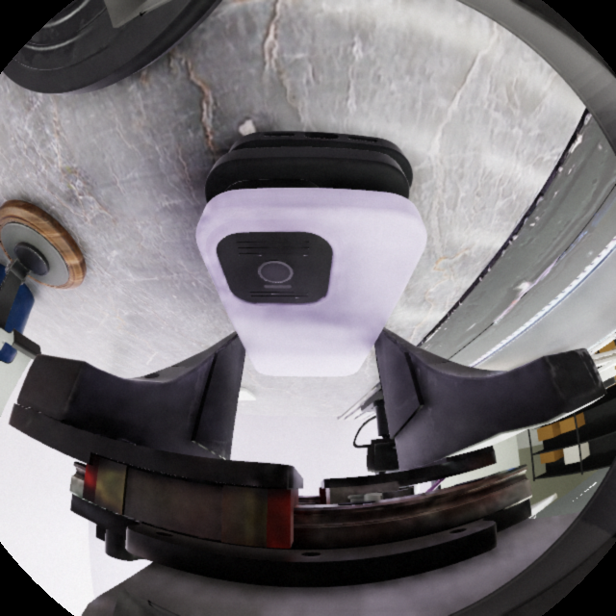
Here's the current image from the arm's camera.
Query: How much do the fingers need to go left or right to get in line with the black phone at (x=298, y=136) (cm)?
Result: left 0.3
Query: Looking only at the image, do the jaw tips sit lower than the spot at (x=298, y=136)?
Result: yes
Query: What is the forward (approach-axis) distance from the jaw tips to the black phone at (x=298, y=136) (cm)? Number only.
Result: 1.7
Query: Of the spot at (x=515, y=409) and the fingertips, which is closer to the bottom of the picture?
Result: the spot at (x=515, y=409)
